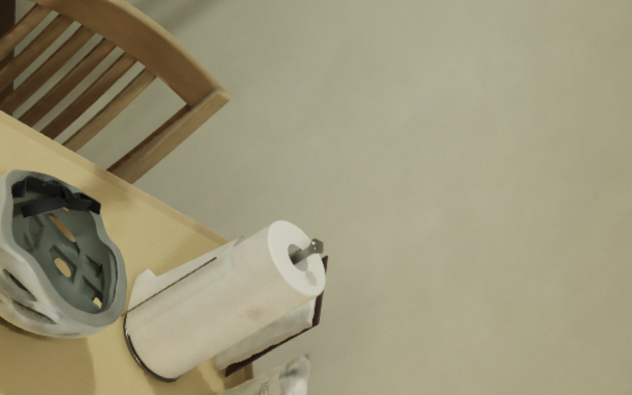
Question: If I'm looking through this camera, how far away is the wooden chair located at column 177, row 64?
Answer: 2.86 m.

Question: How far is the white bag located at column 286, row 389 from where the picture was taken?
Answer: 2.51 m.

Question: I'm wondering how far the paper towel roll located at column 167, row 335 is from the wooden chair located at column 177, row 64.
Answer: 0.53 m.

Question: I'd like the distance from the camera to the point at column 462, row 48.
Answer: 2.87 m.

Question: camera to the bike helmet located at column 25, row 285 distance pls
Answer: 2.27 m.

Question: Give the 3D distance separating the point at column 83, row 205 and the white bag located at column 286, row 389.
Answer: 0.39 m.

Question: Can you tell me which is farther away, the point at column 309, row 199 or the paper towel roll located at column 167, row 335?
Answer: The point at column 309, row 199.

